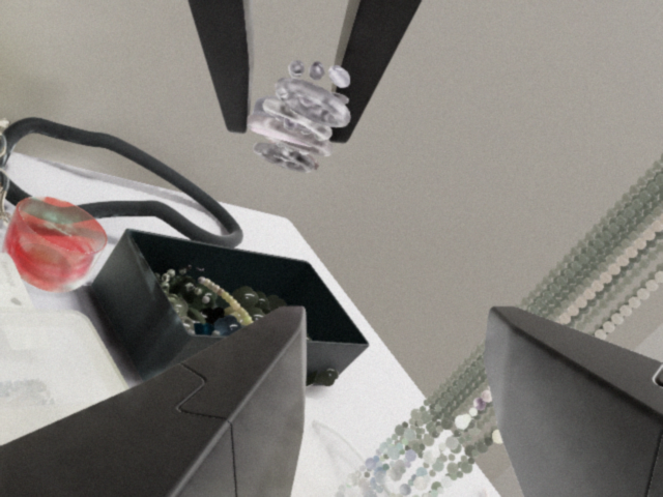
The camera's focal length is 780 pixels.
1. Find the distance between the red clear cup and the camera. Answer in cm. Reply in plain English.
Seen from the camera, the red clear cup lies at a depth of 35 cm.
2. Find the distance between the jewellery at [299, 111] and the camera. Answer in cm. Reply in plain English.
The jewellery at [299, 111] sits 13 cm from the camera.
3. How far from the camera would you say the black cord necklace is, in cm? Reply in plain English.
From the viewpoint of this photo, the black cord necklace is 38 cm away.
4. In this image, is the red clear cup narrower than 6 cm?
yes
